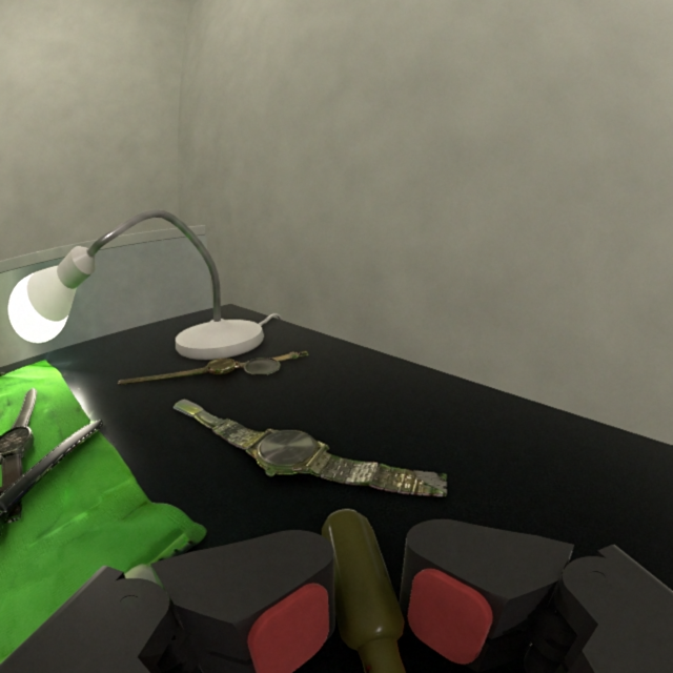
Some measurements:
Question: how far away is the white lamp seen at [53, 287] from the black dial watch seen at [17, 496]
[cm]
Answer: 24.7 centimeters or so.

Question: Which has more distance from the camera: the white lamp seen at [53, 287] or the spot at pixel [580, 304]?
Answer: It would be the spot at pixel [580, 304].

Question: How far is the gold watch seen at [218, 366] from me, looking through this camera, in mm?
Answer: It's 334 millimeters away.

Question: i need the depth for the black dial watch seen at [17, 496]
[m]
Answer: Maybe 0.121 meters.

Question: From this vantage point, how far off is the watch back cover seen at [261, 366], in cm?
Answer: The watch back cover seen at [261, 366] sits about 34.4 centimeters away.

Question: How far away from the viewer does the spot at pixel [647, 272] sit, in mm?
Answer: It's 436 millimeters away.

